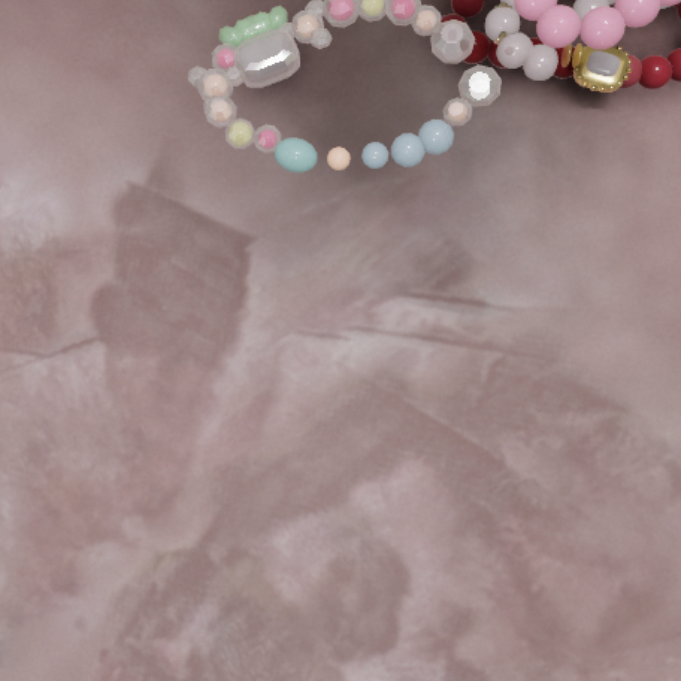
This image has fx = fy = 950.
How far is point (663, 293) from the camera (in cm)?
27.6
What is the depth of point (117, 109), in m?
0.314
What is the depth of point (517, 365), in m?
0.277
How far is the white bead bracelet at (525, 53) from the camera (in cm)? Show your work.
Physical span ~ 2.6 cm
Endpoints: (498, 6), (541, 80)
Span in pixels = sqrt((541 - 498)**2 + (80 - 6)**2) = 86 px
Depth = focal length * physical span / span in pixels = 950 * 2.6 / 86 = 28.7 cm
